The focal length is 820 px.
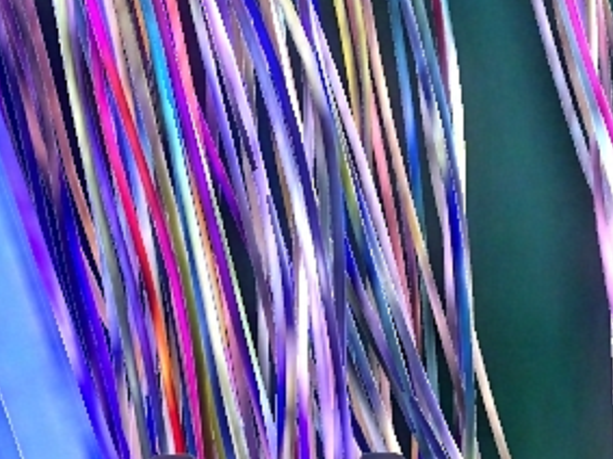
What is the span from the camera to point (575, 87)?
0.386ft

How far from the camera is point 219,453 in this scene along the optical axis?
0.119 m

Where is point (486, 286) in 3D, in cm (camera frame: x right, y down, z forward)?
(2.8, 0.9, 12.6)

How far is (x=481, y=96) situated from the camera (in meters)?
0.123

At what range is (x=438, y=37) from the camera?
115mm

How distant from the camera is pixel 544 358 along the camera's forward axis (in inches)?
4.96

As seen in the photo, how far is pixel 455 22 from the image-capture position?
122mm

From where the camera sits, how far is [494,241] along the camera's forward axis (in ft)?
0.410

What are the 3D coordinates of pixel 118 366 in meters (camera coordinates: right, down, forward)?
(-0.027, 0.020, 0.120)

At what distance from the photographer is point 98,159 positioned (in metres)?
0.112

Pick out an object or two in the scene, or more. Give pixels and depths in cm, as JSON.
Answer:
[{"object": "wire harness", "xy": [243, 453], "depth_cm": 10.8}]
